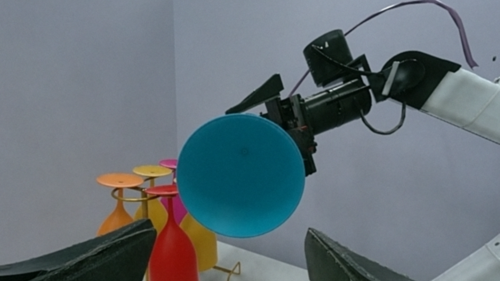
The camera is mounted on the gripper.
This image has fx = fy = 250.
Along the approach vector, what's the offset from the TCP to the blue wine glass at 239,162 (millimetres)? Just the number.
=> 110
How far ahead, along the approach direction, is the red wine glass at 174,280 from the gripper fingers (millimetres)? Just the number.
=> 67
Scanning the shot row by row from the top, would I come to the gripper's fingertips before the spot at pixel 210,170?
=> no
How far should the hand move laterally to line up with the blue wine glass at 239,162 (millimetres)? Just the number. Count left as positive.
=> -6
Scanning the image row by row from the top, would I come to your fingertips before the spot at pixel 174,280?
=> yes
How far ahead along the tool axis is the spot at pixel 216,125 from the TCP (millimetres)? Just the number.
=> 88
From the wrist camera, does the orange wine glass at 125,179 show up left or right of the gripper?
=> left
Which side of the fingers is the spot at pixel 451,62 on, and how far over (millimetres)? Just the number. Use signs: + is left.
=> -241
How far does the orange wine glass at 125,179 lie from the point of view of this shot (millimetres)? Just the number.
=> 446
